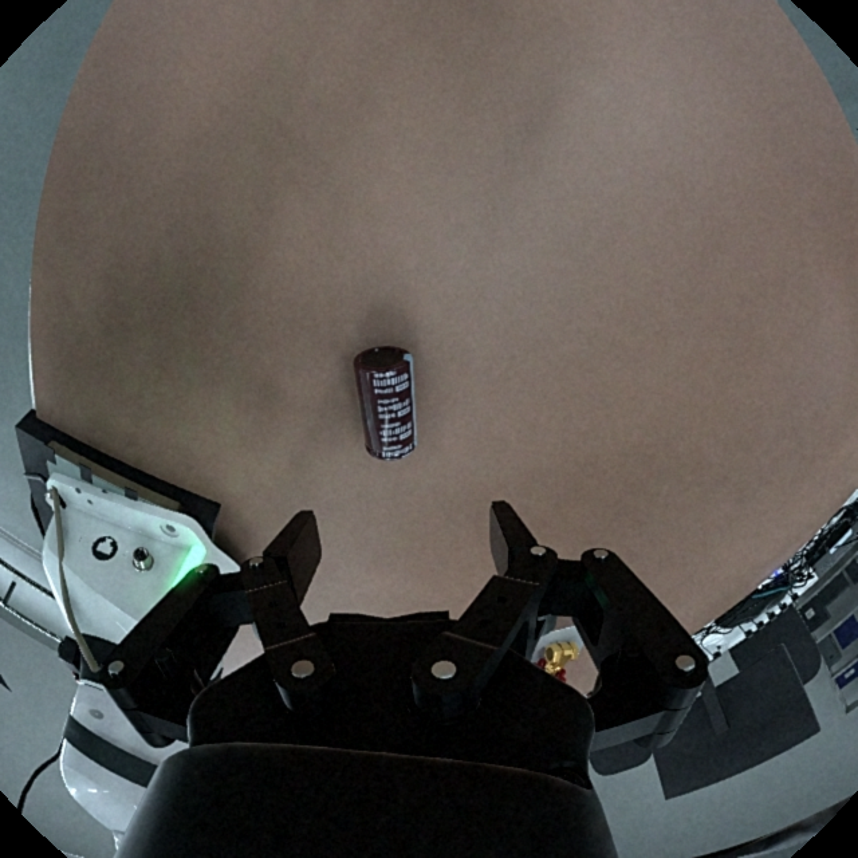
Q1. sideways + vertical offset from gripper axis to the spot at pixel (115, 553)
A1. Left: 22.7 centimeters, down: 6.5 centimeters.

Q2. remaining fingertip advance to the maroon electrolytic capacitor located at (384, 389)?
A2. 4.9 centimeters.

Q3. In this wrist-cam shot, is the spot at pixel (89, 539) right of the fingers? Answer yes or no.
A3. No.

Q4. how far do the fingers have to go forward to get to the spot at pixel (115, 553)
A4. 4.2 centimeters.

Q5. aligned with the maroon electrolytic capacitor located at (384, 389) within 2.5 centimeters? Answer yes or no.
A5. No.

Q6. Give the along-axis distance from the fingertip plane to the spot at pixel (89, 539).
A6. 3.8 centimeters.

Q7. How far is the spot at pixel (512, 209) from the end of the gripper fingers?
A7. 16.6 centimeters.

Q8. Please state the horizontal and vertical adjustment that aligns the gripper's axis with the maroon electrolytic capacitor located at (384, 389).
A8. Left: 1.2 centimeters, up: 5.1 centimeters.

